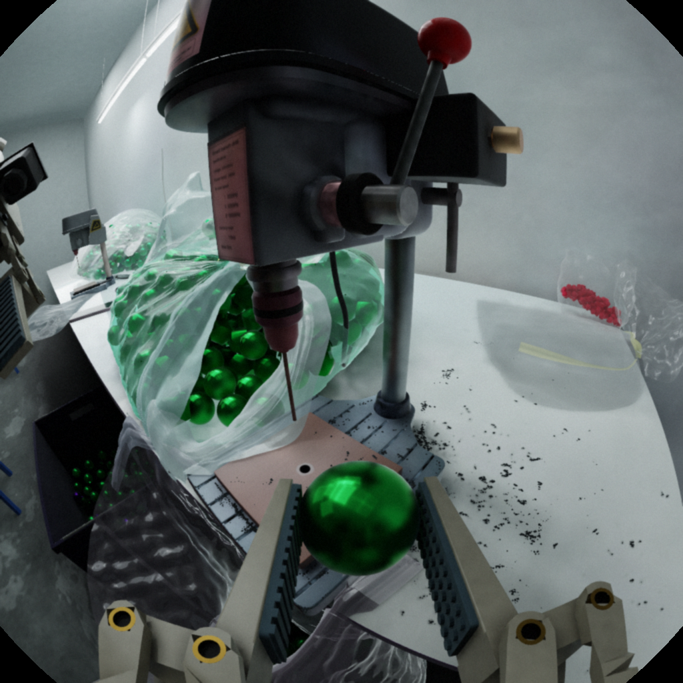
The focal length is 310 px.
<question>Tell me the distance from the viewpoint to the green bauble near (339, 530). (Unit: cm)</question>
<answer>About 6.9 centimetres.</answer>
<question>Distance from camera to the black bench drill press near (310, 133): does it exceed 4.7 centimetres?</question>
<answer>Yes.</answer>
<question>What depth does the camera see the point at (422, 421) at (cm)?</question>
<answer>About 31.9 centimetres.</answer>
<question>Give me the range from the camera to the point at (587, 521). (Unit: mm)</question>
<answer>About 173 millimetres.</answer>
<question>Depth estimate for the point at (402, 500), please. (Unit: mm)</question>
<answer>About 76 millimetres.</answer>
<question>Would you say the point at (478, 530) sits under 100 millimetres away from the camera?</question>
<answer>No.</answer>
